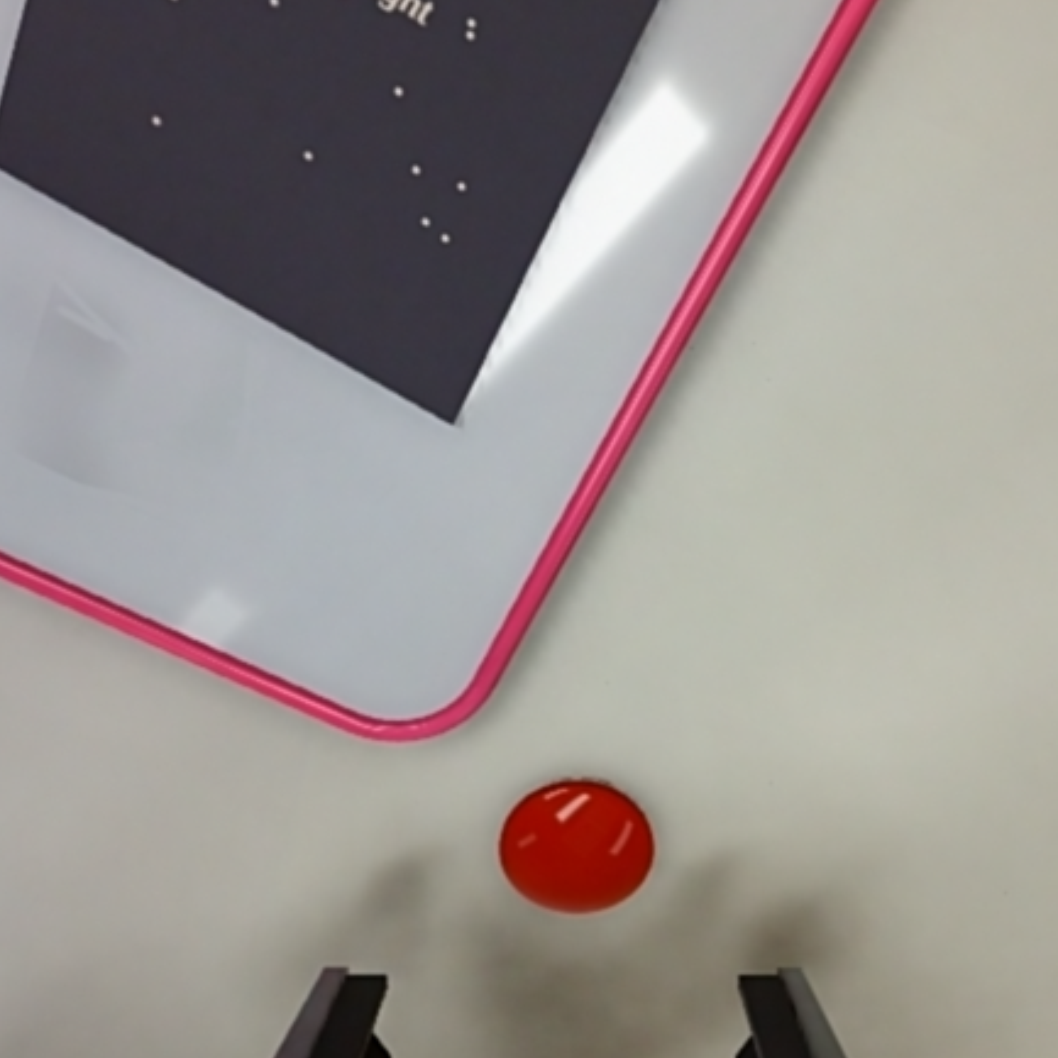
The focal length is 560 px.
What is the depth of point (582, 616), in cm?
12.9
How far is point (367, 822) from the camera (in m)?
0.142
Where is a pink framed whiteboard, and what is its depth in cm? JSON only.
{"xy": [103, 379], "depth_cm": 10.9}
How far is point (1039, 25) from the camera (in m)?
0.102
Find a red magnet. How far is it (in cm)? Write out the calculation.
Location: (563, 824)
Opposite edges: (499, 846), (654, 846)
Size in pixels = 654 - 499 = 155 px
True size: about 3.9 cm
Distance from the camera = focal length * true size / size in pixels = 560 * 3.9 / 155 = 14.1 cm
